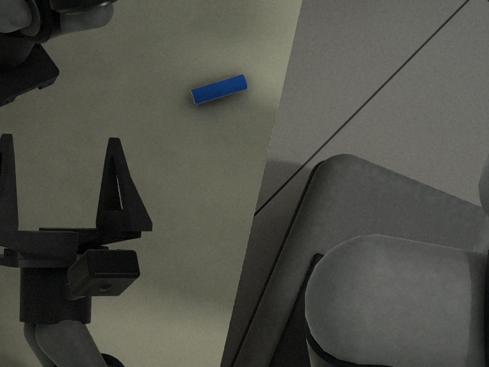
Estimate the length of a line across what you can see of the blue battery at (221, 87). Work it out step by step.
Real size ≈ 5.1 cm
Edges: (191, 97), (246, 80)
Size in pixels = sqrt((246 - 191)^2 + (97 - 80)^2) = 58 px
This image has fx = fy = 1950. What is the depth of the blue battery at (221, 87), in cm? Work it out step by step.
Distance from the camera = focal length * real size / size in pixels = 1950 * 5.1 / 58 = 171.5 cm
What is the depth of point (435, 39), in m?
2.548
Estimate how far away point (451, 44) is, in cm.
254.7
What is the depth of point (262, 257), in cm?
245.9
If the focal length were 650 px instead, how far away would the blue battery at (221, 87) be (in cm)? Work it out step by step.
Distance from the camera = focal length * real size / size in pixels = 650 * 5.1 / 58 = 57.2 cm
